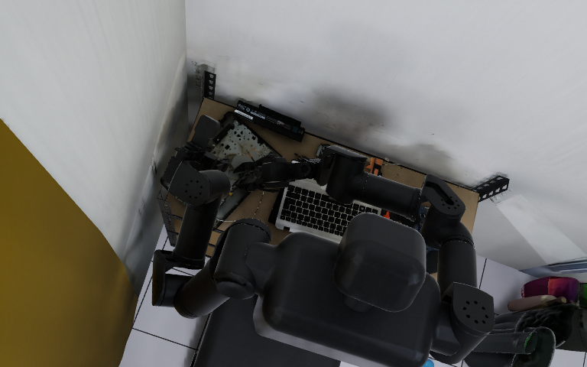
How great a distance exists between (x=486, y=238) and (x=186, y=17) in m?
1.391

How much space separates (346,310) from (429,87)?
542 millimetres

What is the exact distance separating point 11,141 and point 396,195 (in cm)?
98.2

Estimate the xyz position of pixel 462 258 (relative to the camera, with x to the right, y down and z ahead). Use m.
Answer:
(0.366, 0.162, 1.278)

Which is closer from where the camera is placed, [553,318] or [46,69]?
[46,69]

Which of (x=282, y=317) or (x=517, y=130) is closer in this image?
(x=282, y=317)

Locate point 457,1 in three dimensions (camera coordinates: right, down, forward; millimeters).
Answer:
(283, -314, 1016)

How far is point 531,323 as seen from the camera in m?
2.023

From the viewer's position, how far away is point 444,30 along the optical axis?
1102mm

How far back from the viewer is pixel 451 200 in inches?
53.97

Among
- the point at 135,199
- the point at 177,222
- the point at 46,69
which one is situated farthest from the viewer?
the point at 177,222

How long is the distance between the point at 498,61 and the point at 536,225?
3.040 ft

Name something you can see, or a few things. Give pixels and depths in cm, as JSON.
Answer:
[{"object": "black laptop battery", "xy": [274, 124], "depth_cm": 167.8}, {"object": "black laptop bottom case", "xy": [227, 121], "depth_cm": 167.8}]

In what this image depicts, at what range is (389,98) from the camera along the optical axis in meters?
1.421

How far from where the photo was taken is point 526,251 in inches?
85.89

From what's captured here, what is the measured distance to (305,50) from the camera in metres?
1.336

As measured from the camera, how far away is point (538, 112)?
126.0 cm

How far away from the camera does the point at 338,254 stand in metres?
1.033
